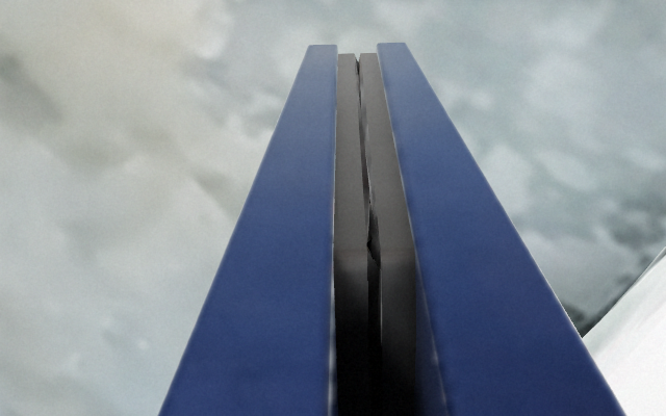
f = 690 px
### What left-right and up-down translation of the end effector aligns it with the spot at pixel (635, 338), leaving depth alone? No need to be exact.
To line the gripper up with the spot at pixel (635, 338), it should move 2 in to the right and 1 in down.

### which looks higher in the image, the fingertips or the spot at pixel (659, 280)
The fingertips are higher in the image.

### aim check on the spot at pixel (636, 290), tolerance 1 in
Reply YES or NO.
NO

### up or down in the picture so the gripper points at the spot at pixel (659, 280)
In the wrist camera frame, the gripper points at the spot at pixel (659, 280) by going down.

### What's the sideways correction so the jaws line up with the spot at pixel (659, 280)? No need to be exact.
The side offset from the fingertips to the spot at pixel (659, 280) works out to 2 in to the right.

